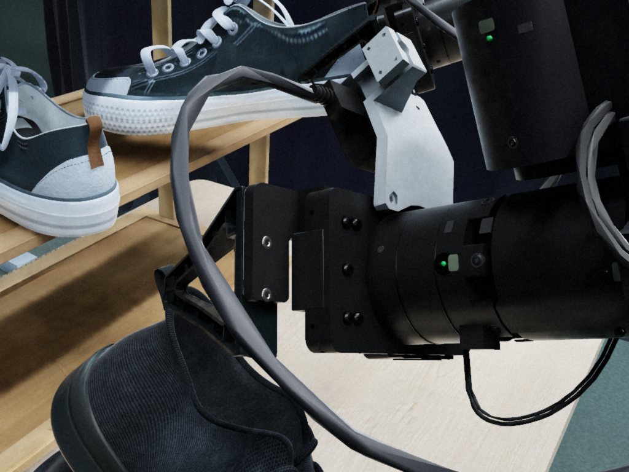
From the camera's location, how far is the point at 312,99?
322 mm

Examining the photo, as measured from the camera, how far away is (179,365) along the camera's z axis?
1.336 ft

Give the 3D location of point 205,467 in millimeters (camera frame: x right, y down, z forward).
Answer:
(-58, 124, 402)

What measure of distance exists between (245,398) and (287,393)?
276 mm

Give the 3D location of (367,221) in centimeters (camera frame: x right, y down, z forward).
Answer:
(2.2, -0.6, 31.0)

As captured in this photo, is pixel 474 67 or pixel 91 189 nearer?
pixel 474 67

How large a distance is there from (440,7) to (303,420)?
0.332 m

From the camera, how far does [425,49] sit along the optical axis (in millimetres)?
565

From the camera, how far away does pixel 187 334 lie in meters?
0.450

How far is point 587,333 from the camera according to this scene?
0.262 meters

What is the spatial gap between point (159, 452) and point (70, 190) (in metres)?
0.191

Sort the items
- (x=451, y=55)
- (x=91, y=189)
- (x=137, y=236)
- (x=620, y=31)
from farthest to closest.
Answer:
(x=137, y=236), (x=451, y=55), (x=91, y=189), (x=620, y=31)

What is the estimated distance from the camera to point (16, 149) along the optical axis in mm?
531

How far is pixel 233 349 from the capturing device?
0.292m

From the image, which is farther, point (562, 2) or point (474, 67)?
point (474, 67)

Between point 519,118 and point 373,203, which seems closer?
point 519,118

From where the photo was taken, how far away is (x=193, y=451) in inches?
15.92

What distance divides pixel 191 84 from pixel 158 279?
0.773 ft

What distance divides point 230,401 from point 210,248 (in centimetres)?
16.9

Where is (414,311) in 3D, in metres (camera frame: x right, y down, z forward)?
(0.039, 0.029, 0.294)

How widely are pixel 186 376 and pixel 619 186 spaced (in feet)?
0.811

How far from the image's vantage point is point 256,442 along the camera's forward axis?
40.2cm

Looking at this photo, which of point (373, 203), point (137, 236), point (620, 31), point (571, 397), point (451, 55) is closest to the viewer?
point (620, 31)
